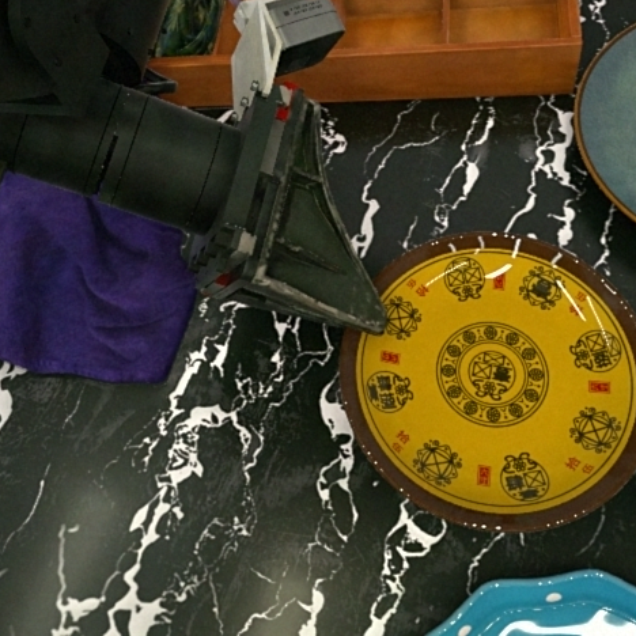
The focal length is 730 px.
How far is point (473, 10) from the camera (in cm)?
57.7
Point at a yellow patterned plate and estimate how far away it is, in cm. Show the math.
Position in the image: (551, 412)
Opposite edges: (425, 510), (575, 255)
Apparent size = sqrt((575 - 425)^2 + (510 - 255)^2) = 296 px
Real size ≈ 15.2 cm
Depth = focal length * real size / apparent size = 730 * 15.2 / 296 = 37.5 cm
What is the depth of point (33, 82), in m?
0.28
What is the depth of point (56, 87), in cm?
28.2
